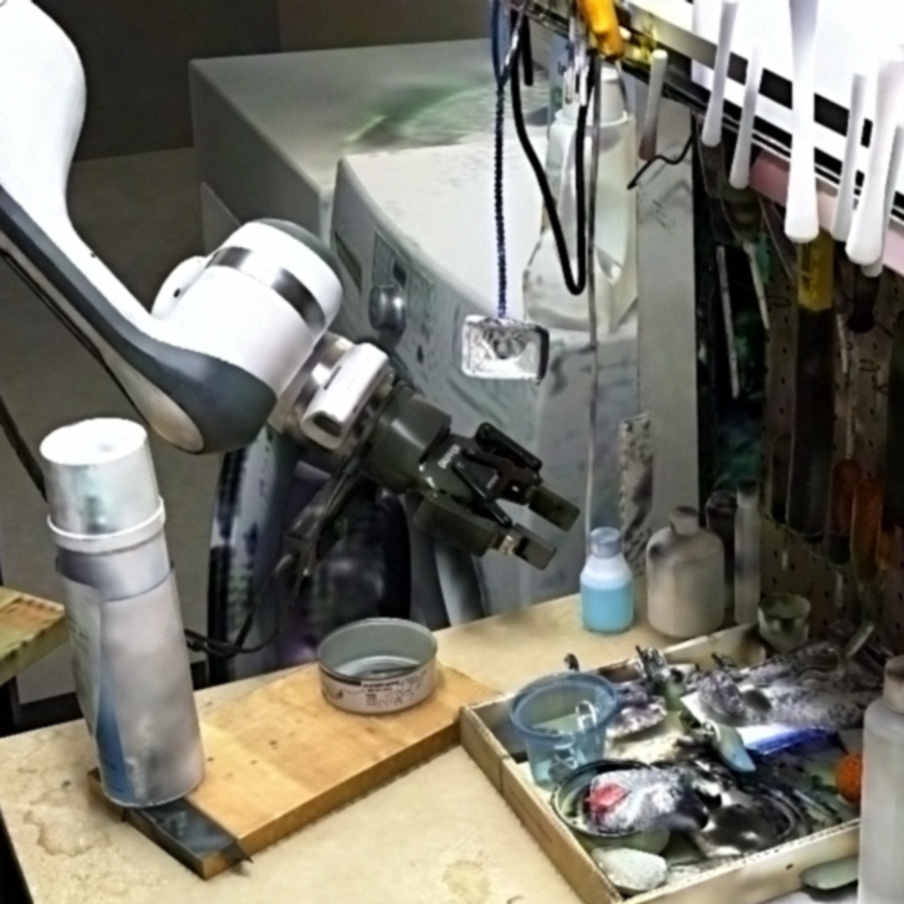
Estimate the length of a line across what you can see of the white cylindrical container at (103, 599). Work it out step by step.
Actual size ≈ 7.3 cm
Opposite edges: (73, 680), (188, 661)
Apparent size = sqrt((188 - 73)^2 + (680 - 661)^2) = 117 px
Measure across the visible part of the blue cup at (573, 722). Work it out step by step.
Actual size ≈ 7.0 cm
Opposite edges: (524, 743), (618, 704)
Apparent size = sqrt((618 - 524)^2 + (743 - 704)^2) = 102 px
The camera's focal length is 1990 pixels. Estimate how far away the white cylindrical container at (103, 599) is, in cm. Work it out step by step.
Distance = focal length * actual size / apparent size = 1990 * 7.3 / 117 = 124.2 cm
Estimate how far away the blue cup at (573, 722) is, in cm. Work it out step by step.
Distance = focal length * actual size / apparent size = 1990 * 7.0 / 102 = 136.6 cm
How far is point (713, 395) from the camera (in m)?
1.55
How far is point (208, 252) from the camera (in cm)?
321.5
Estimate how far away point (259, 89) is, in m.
3.00
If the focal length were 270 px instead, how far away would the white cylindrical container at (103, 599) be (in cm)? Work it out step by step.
Distance = focal length * actual size / apparent size = 270 * 7.3 / 117 = 16.8 cm
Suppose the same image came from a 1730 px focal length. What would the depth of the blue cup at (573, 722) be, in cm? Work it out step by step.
Distance = focal length * actual size / apparent size = 1730 * 7.0 / 102 = 118.7 cm
